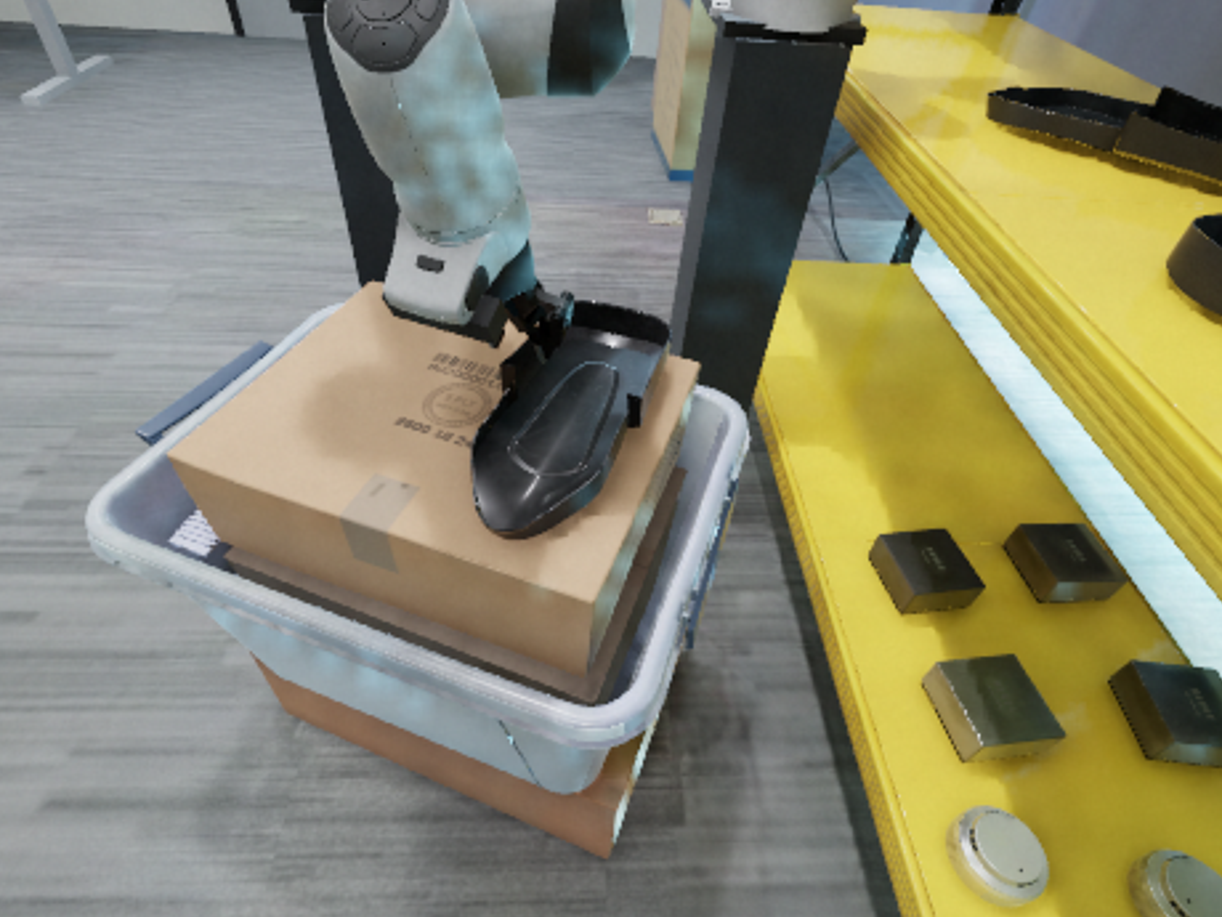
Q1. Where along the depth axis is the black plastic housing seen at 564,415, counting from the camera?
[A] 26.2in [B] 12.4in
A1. [A] 26.2in

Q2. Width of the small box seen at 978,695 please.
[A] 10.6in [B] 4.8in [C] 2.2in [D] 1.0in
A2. [B] 4.8in

